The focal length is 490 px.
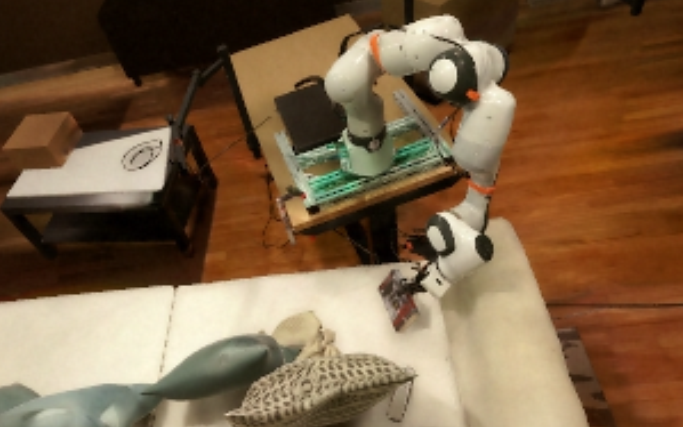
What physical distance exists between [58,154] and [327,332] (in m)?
1.807

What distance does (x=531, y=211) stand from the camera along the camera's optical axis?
2.444m

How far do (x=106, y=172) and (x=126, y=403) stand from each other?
1451mm

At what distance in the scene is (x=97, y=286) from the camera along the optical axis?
2.455 metres

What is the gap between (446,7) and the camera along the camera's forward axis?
8.884 feet

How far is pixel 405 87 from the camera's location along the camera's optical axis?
1.980 meters

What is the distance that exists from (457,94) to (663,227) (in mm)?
1664

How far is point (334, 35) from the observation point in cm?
233.0

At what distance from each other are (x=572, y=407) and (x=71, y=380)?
1.496 m

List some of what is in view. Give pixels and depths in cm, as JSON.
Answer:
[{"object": "blue pillow", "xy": [225, 364], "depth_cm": 118.0}, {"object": "book", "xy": [400, 320], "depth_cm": 149.5}]

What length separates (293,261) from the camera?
241.0 centimetres

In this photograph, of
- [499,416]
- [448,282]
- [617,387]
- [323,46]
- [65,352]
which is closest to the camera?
[499,416]

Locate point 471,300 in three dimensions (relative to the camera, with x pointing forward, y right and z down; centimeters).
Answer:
(144.4, 36.9, 25.5)

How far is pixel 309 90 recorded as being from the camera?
1.955 metres

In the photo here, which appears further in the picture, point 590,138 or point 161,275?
point 590,138

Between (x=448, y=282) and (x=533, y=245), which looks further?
(x=533, y=245)

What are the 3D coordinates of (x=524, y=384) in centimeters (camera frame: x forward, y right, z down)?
(120.5, 43.9, 41.9)

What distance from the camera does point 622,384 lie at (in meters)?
1.825
